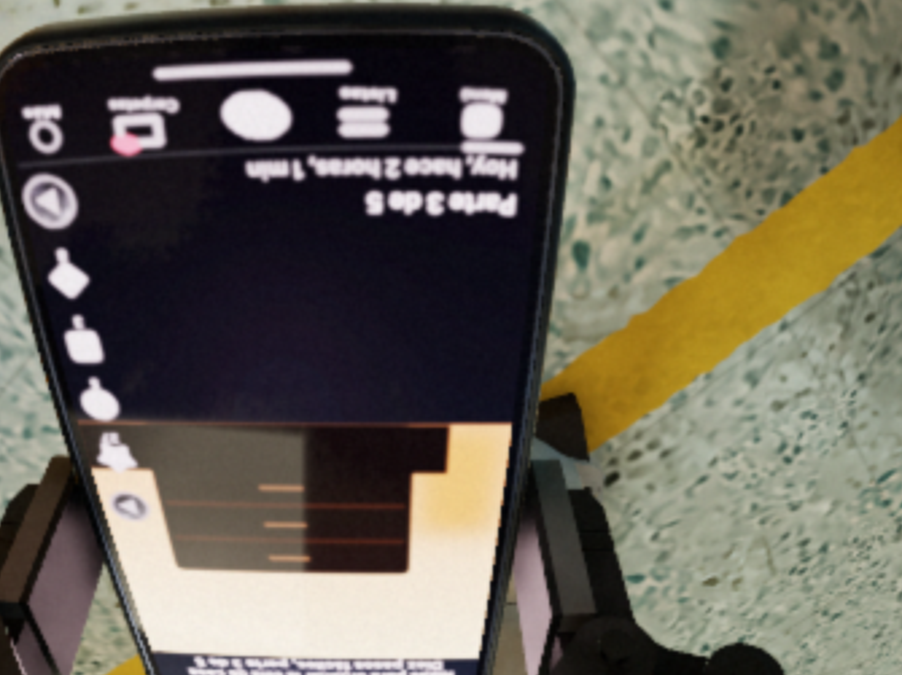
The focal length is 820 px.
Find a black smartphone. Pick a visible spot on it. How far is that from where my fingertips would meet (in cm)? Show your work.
Where the fingertips would meet: at (304, 486), depth ≈ 14.9 cm
Black smartphone: at (313, 590), depth ≈ 14.8 cm
Ahead = object depth - fingertip depth = 14.8 - 14.9 = -0.1 cm
Right of the fingertips ≈ 0.2 cm
Down from the fingertips ≈ 1.9 cm
Straight-line distance = √(ahead² + right² + down²) = √((-0.1)² + 0.2² + 1.9²) = 1.9 cm
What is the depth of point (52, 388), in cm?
12.0
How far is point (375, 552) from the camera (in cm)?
14.2
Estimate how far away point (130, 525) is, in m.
0.138
